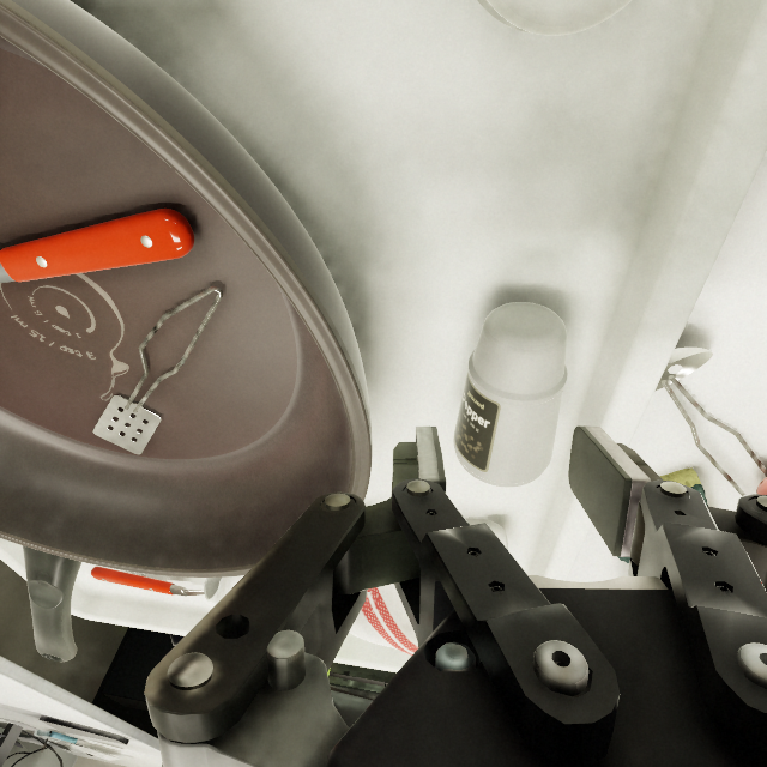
To reach the small steel ladle, how far do I go left or right, up or down, forward or back?
A) left by 3 in / up by 1 in / forward by 2 in B) right by 3 in / up by 1 in / forward by 2 in

B

To reach the red-handled utensil at pixel (162, 230), how far do I go left or right, up or down, forward or back?
A) right by 5 in / down by 3 in / forward by 2 in B) left by 5 in / up by 3 in / forward by 2 in C) right by 5 in / up by 3 in / forward by 2 in D) left by 5 in / down by 3 in / forward by 2 in

B

To reach pixel (53, 506), how far do I go left or right, up or down, forward or back?
A) left by 10 in / down by 4 in / forward by 5 in B) left by 10 in / up by 4 in / forward by 5 in C) right by 10 in / up by 4 in / forward by 5 in D) right by 10 in / down by 4 in / forward by 5 in

A

Is the fingertip distance to pixel (583, 297) shorter than 6 in?
A) No B) Yes

B

In the approach direction, what's the distance between the fingertips and the small steel slotted utensil at pixel (120, 427)?
A) 17 in B) 9 in C) 5 in

C

